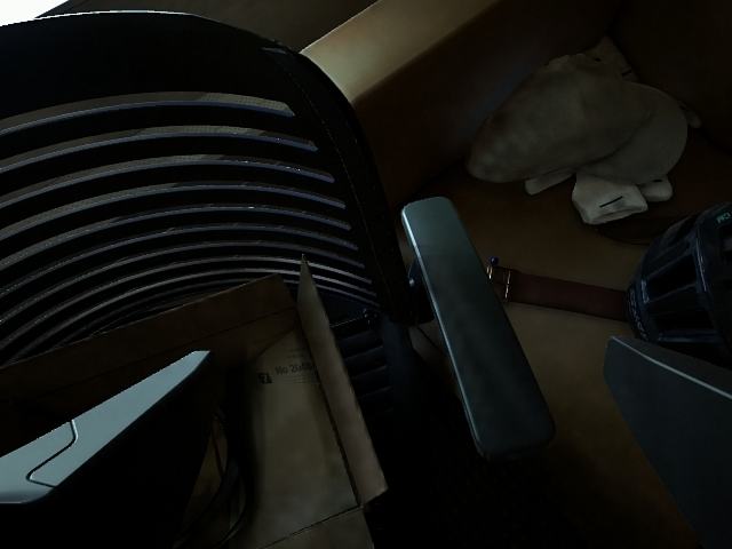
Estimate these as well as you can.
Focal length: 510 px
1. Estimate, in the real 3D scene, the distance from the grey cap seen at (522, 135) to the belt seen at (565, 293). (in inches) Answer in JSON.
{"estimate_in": 8.1}
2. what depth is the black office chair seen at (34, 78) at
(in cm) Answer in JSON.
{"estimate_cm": 33.8}
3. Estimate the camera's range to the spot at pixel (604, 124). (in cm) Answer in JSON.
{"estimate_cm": 65.2}
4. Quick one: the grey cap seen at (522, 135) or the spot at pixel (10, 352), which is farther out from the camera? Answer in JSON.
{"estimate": "grey cap seen at (522, 135)"}
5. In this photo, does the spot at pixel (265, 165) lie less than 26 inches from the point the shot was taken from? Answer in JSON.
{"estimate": true}
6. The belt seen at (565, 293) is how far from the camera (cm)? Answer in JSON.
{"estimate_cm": 64.4}
